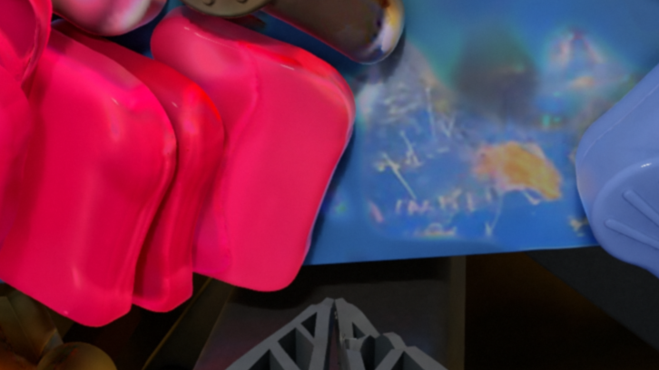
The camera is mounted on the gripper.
The straight-line distance between the gripper tips and point [223, 333] is 212mm.
To line up with point [59, 231], the gripper must shift left.
Looking down the gripper's axis, the fingertips are behind point [59, 231] by 127mm.
